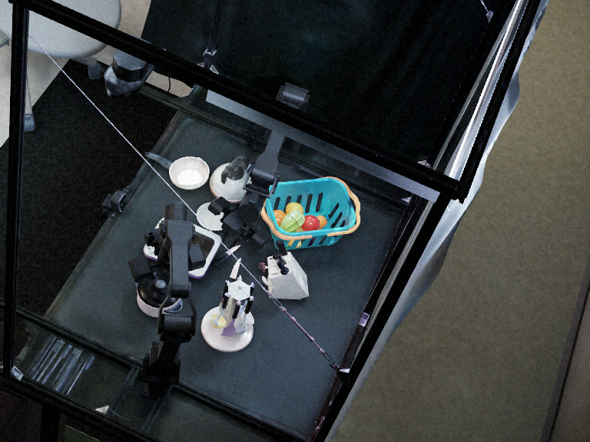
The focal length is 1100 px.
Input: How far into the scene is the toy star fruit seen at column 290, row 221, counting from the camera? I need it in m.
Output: 3.08 meters.
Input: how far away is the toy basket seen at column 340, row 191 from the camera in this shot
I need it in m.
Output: 3.13 meters.
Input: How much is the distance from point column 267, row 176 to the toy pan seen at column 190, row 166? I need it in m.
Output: 0.42 meters.
